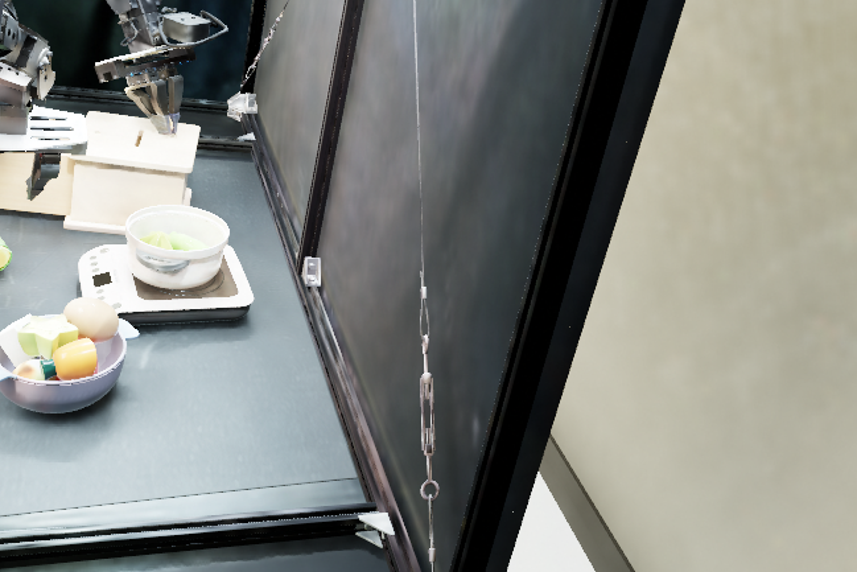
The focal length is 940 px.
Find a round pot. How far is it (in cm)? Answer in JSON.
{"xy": [176, 271], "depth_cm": 107.3}
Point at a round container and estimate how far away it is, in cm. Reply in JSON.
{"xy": [36, 398], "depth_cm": 87.8}
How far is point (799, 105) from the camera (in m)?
1.520
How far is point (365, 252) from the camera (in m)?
1.052
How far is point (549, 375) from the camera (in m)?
0.648
